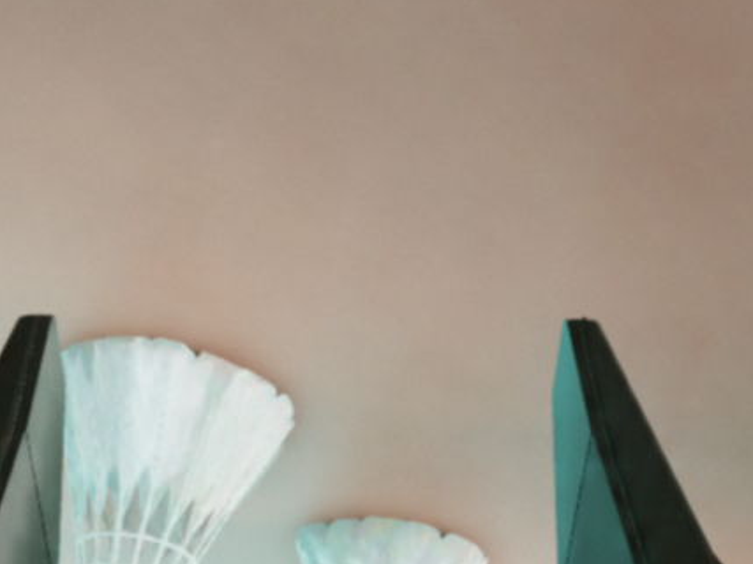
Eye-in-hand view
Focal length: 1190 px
### How far is it, along the gripper's heading, from the fingertips to the shuttlecock seen at (x=133, y=429)?
approximately 4.0 inches

### Looking at the image, does the shuttlecock seen at (x=133, y=429) sit to the right of the end effector? (yes/no)
no

### what's the side-to-side gap from the fingers to the surface at (x=256, y=378)
left by 0.5 inches

